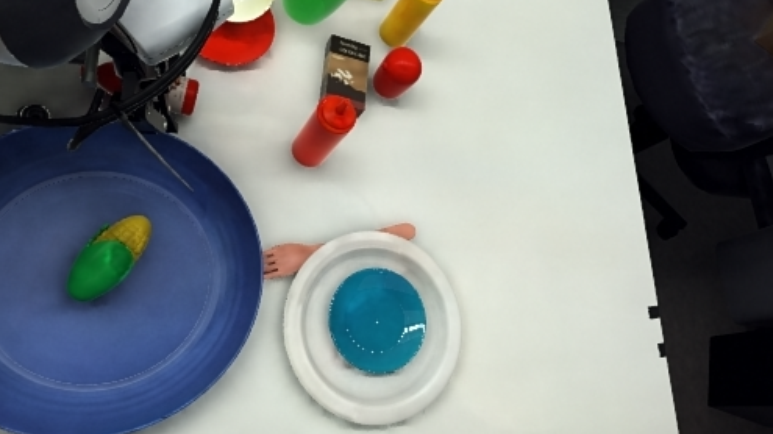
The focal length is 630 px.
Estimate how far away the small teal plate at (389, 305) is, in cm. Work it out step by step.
True size ≈ 9.6 cm
Opposite edges: (377, 268), (377, 372)
Size in pixels = 372 - 268 = 104 px
Depth = focal length · true size / size in pixels = 630 · 9.6 / 104 = 58.2 cm
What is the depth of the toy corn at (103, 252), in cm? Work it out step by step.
True size ≈ 3.9 cm
Opposite edges: (90, 239), (126, 274)
Size in pixels = √((126 - 90)² + (274 - 239)²) = 50 px
Depth = focal length · true size / size in pixels = 630 · 3.9 / 50 = 49.1 cm
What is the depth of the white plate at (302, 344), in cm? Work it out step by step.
True size ≈ 17.5 cm
Opposite edges: (372, 231), (372, 424)
Size in pixels = 424 - 231 = 193 px
Depth = focal length · true size / size in pixels = 630 · 17.5 / 193 = 57.1 cm
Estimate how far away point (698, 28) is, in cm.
105.4
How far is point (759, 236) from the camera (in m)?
1.810
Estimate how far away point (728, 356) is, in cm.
175.3
